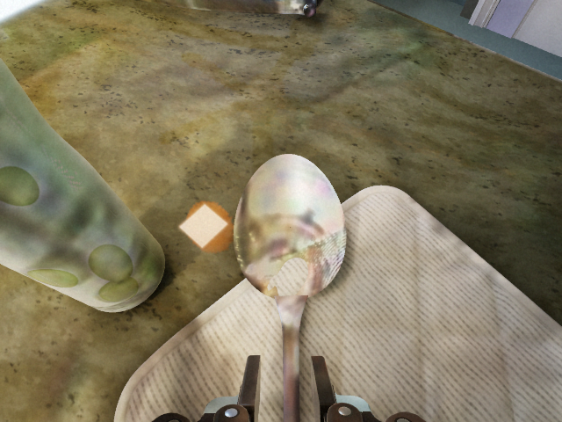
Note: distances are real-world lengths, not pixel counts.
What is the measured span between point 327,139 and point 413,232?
0.10m

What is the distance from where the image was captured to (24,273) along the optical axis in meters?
0.14

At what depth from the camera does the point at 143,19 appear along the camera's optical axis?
1.158 feet

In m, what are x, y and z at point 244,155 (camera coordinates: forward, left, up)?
(0.260, 0.028, 0.043)

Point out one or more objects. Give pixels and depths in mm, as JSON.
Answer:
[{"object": "metal spoon", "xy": [267, 207], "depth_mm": 217}]

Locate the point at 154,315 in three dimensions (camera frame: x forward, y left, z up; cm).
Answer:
(20.3, 7.6, -6.2)

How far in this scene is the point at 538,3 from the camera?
1218mm

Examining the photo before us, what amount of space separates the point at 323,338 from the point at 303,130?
0.16 m

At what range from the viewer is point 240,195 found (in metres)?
0.24

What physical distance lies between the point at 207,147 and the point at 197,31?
0.503 ft

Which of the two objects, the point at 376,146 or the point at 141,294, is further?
the point at 376,146

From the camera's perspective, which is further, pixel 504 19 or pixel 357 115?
pixel 504 19

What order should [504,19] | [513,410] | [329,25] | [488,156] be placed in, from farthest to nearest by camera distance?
[504,19], [329,25], [488,156], [513,410]

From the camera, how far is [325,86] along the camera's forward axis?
295 millimetres

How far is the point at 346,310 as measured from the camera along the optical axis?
0.632 ft

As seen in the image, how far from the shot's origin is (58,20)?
14.06 inches

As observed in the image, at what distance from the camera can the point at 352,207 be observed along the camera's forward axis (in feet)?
0.74

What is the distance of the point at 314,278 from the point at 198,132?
15.4 cm
